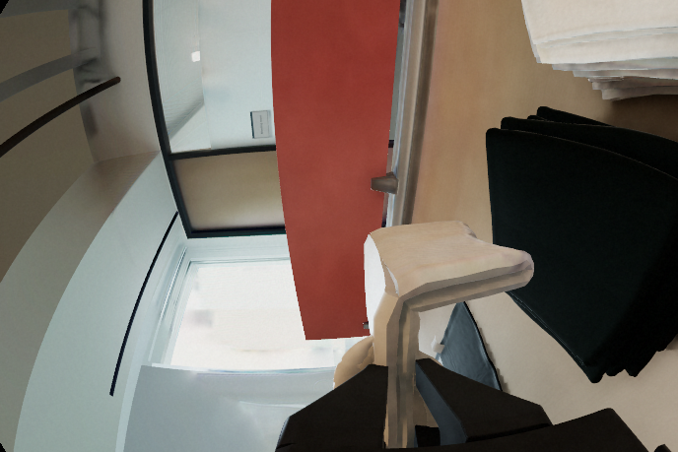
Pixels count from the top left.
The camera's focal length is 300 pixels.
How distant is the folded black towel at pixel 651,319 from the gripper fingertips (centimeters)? 17.2 centimeters
